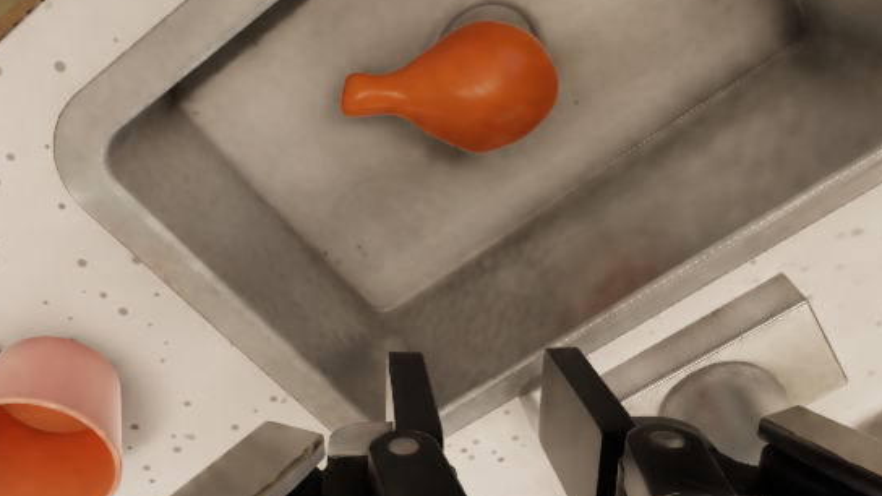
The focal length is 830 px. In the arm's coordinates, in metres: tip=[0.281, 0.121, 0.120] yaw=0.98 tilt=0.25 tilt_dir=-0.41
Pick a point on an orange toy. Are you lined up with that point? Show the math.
Orange toy: at (472, 76)
Where the gripper would land: (394, 99)
Error right in the picture ~ 0.027 m
Error up in the picture ~ 0.011 m
Picture right, in the arm's axes = (cos(yaw), sin(yaw)) = (cos(0.98), sin(0.98)) = (0.557, 0.830)
Picture up, in the arm's axes = (-sin(yaw), cos(yaw)) = (-0.830, 0.557)
Move = error right * picture right + error up * picture up = 0.027 * (0.557, 0.830) + 0.011 * (-0.830, 0.557) = (0.006, 0.029) m
Goal = tip + move = (0.281, 0.121) + (0.006, 0.029) = (0.287, 0.150) m
Distance to move = sqrt(0.006**2 + 0.029**2) = 0.030 m
Lined up (within 0.02 m)? 0.030 >= 0.02, so no
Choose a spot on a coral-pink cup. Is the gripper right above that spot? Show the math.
Coral-pink cup: at (52, 441)
Where the gripper would land: (394, 99)
Error right in the picture ~ -0.132 m
Error up in the picture ~ -0.107 m
Picture right, in the arm's axes = (cos(yaw), sin(yaw)) = (cos(0.98), sin(0.98)) = (0.557, 0.830)
Picture up, in the arm's axes = (-sin(yaw), cos(yaw)) = (-0.830, 0.557)
Move = error right * picture right + error up * picture up = -0.132 * (0.557, 0.830) + (-0.107) * (-0.830, 0.557) = (0.015, -0.169) m
Goal = tip + move = (0.281, 0.121) + (0.015, -0.169) = (0.296, -0.048) m
Distance to move = sqrt(0.015**2 + (-0.169)**2) = 0.170 m
Lined up (within 0.02 m)? 0.170 >= 0.02, so no
